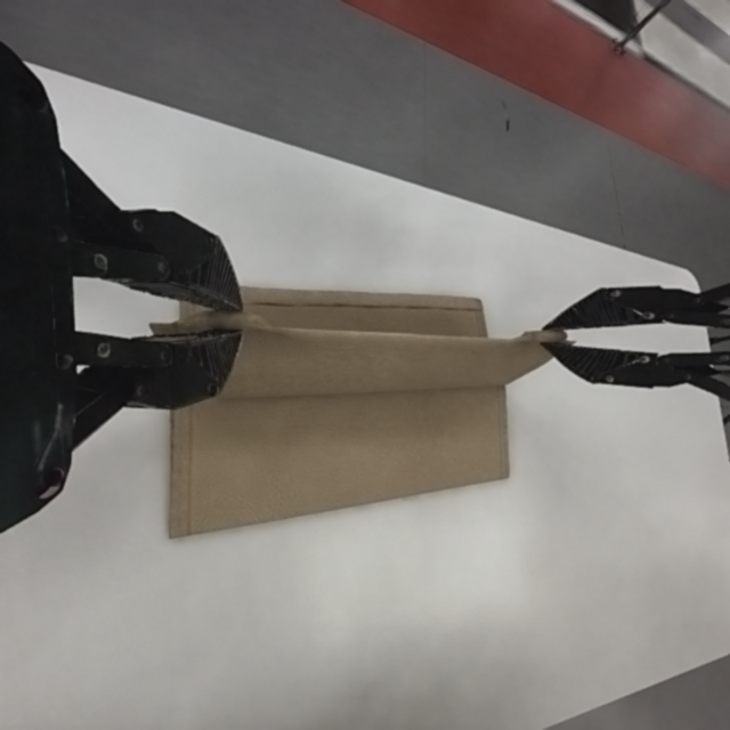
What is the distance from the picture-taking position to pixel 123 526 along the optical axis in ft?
0.82

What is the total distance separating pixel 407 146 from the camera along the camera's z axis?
57.62 inches

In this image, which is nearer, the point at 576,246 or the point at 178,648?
the point at 178,648

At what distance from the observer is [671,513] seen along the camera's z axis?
18.91 inches

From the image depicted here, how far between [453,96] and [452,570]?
2.01 m

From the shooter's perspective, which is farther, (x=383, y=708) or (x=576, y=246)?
(x=576, y=246)

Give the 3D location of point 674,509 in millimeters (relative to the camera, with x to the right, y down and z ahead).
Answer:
(447, 208, 485)

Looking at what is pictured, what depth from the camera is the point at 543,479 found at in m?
0.41

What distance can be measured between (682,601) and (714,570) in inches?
3.57

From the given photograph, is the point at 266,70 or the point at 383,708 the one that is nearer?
the point at 383,708

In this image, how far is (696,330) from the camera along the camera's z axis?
0.58m

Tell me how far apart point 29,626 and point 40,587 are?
0.076 ft

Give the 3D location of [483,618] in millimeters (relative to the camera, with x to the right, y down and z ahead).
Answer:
(122, 262, 346)

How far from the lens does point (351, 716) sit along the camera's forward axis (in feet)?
0.94

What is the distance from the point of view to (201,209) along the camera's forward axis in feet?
1.02

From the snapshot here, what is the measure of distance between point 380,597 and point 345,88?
1.75m

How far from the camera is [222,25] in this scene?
1.24m
